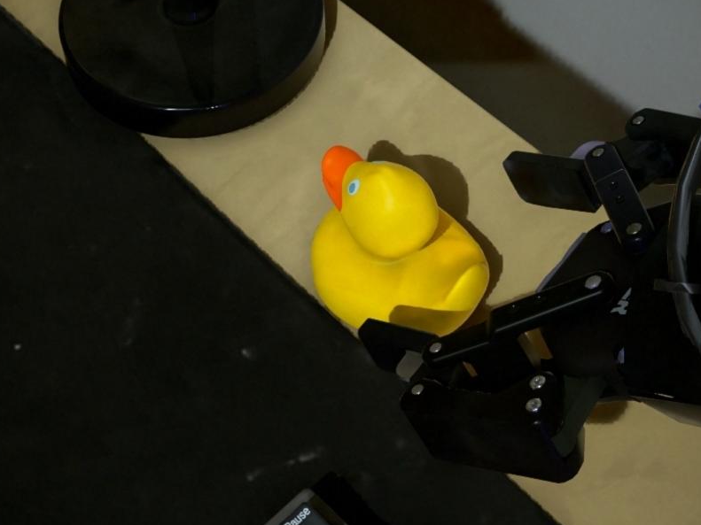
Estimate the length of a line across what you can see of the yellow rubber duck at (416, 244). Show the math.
Real size ~ 6.8 cm
Edges: (314, 232), (483, 253)
Size in the image = sqrt((483 - 314)**2 + (253 - 232)**2) = 170 px
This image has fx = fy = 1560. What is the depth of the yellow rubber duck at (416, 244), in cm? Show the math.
Distance = focal length * real size / size in the image = 1560 * 6.8 / 170 = 62.4 cm
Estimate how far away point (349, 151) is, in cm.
60.6
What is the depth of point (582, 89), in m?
1.247
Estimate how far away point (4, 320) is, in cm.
63.9
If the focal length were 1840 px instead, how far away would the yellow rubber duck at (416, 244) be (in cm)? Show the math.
Distance = focal length * real size / size in the image = 1840 * 6.8 / 170 = 73.6 cm
